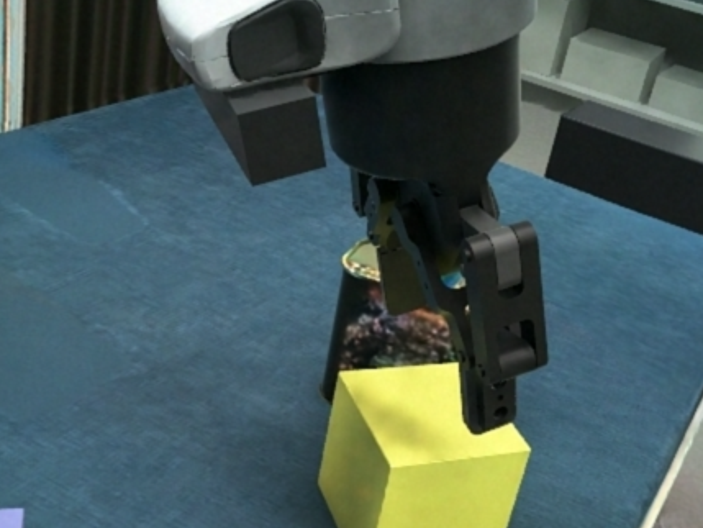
Input: Work out how far the point at (590,130) is from the camera's viewpoint.
Output: 2.157 m
Input: depth from camera for the point at (666,194)
Output: 2.114 m
Input: Which is farther out, the point at (643,302) or the point at (31,441)?
Output: the point at (643,302)
Input: Say the depth of the point at (215,514).
Output: 0.460 m
Input: The point at (326,505) — depth?
Output: 0.477 m
Input: If I drew a straight line from the point at (326,505) to the point at (349,281), how long would it be?
Output: 0.118 m
Input: Give me the range from the camera to the point at (349,281).
Output: 0.515 m
